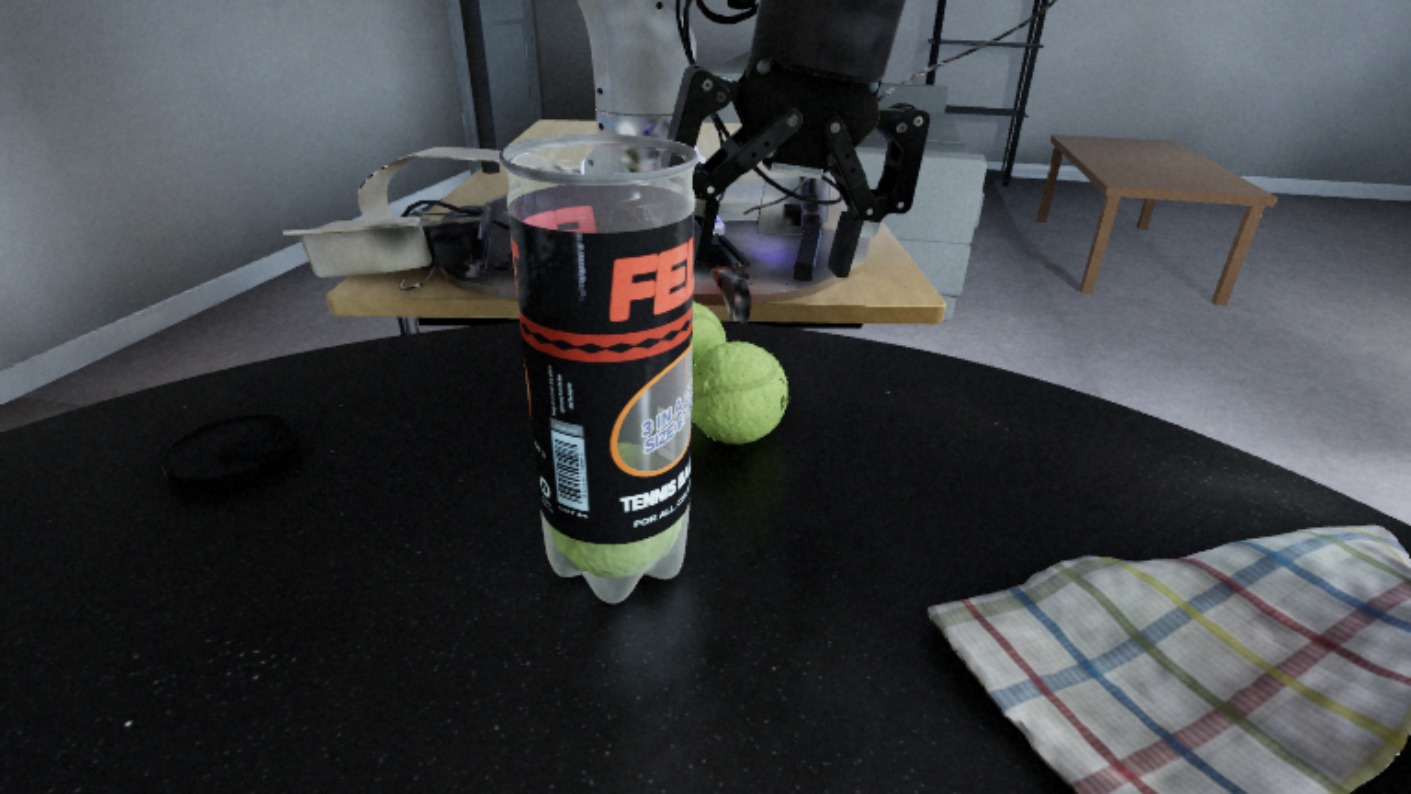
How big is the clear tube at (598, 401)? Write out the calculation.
Real size ~ 21.5 cm
Opposite edges: (598, 134), (598, 598)
Size in pixels = 598 - 134 = 464 px
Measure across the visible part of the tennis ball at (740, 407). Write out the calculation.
Real size ~ 6.6 cm
Opposite edges: (740, 341), (740, 444)
Size in pixels = 444 - 341 = 103 px
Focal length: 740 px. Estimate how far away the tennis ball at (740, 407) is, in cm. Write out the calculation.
Depth = focal length * real size / size in pixels = 740 * 6.6 / 103 = 47.4 cm
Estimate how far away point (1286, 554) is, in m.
0.358
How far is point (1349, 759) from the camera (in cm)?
27.9
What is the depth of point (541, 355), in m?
0.302
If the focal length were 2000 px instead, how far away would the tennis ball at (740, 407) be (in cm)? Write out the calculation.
Depth = focal length * real size / size in pixels = 2000 * 6.6 / 103 = 128.2 cm
